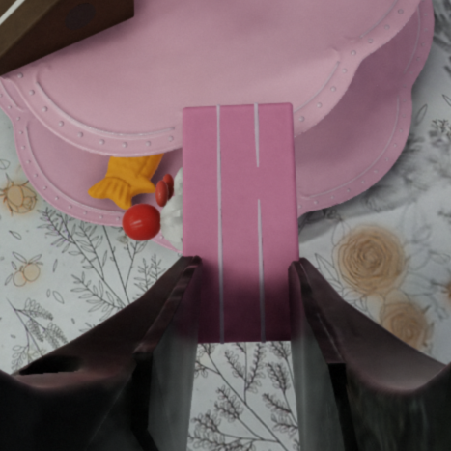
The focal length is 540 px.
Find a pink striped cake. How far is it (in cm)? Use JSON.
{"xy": [242, 211], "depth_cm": 14.6}
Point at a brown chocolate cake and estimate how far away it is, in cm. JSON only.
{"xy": [4, 6], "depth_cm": 19.2}
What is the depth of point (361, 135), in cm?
29.7
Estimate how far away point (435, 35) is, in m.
0.331
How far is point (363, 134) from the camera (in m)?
0.297
